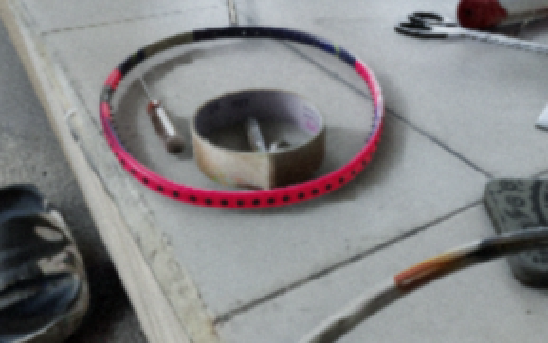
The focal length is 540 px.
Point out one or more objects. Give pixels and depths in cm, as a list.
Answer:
- black slide slipper (14, 300): 66.5 cm
- masking tape roll (228, 108): 36.7 cm

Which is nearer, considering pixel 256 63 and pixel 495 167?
pixel 495 167

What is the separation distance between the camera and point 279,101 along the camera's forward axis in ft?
1.21

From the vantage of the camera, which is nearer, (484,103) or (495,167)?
(495,167)

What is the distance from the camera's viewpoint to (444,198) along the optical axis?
302 millimetres

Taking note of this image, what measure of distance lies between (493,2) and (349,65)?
0.18 m

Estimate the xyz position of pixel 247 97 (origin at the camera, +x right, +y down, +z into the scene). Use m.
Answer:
(-0.016, -0.050, 0.368)

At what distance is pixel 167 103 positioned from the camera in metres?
0.41

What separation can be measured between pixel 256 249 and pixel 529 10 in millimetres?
420

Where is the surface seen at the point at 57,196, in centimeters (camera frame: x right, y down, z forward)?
(-32.3, 3.7, 86.2)

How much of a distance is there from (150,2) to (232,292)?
1.447 feet

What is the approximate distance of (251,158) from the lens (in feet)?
0.99

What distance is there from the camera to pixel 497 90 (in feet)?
1.36

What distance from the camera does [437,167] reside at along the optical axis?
0.33 m

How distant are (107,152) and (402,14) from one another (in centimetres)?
35.8

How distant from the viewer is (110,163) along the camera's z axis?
1.141 feet

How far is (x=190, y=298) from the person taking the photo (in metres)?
0.25
